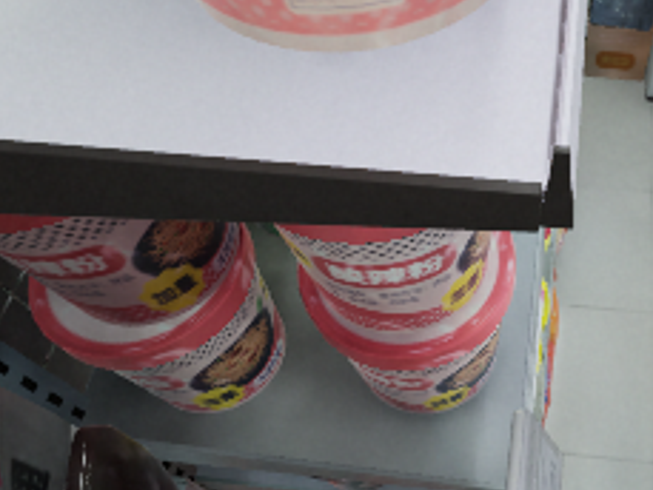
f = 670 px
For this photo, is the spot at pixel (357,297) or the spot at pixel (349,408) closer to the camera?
spot at pixel (357,297)
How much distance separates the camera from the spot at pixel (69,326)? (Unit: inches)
14.8
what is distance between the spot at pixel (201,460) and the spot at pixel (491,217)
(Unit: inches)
13.9
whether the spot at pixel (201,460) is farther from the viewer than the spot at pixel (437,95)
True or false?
True.
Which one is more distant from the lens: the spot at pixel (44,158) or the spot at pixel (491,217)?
spot at pixel (44,158)
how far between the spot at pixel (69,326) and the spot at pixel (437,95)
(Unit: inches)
10.4
